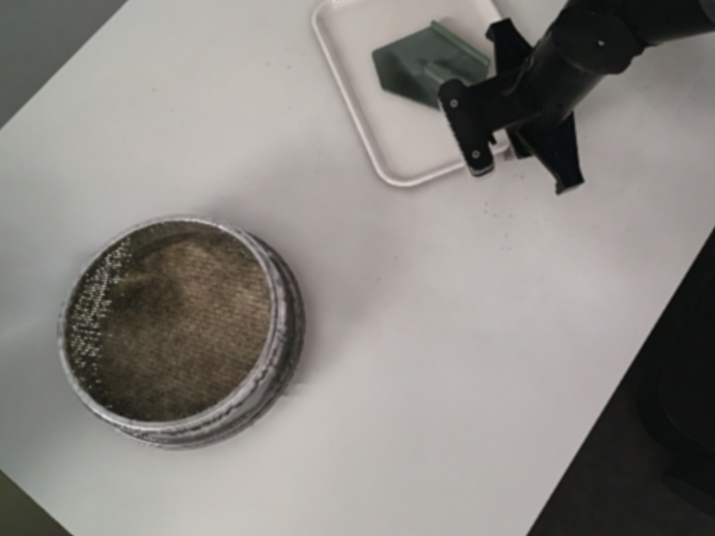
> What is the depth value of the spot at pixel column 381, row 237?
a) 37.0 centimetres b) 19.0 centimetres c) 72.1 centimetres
c
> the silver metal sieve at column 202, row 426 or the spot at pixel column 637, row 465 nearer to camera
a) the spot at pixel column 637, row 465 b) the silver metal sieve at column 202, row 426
b
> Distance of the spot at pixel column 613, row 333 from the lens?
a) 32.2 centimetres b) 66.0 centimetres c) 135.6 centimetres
b
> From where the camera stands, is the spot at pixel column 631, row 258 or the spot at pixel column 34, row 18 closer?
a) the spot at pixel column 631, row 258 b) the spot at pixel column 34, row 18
a
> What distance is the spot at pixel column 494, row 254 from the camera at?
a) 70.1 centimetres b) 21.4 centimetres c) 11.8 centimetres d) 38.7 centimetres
a
